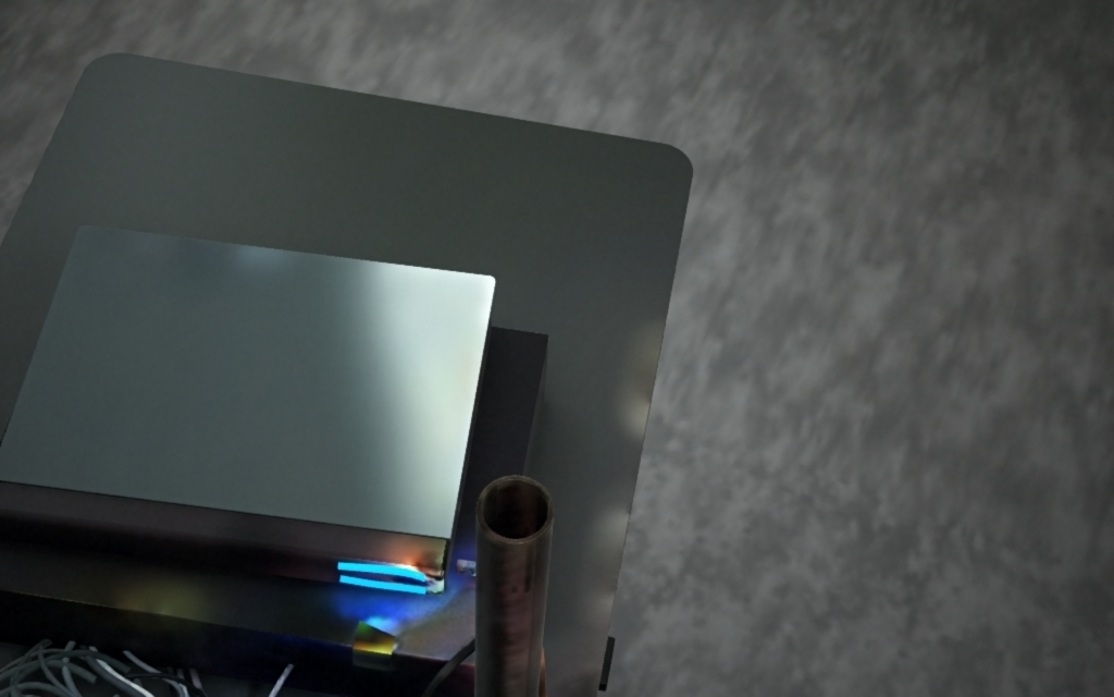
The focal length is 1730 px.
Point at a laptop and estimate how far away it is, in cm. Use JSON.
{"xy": [276, 425], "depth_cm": 129.9}
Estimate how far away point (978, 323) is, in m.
2.736
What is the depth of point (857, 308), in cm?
274.3
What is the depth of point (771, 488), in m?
2.536
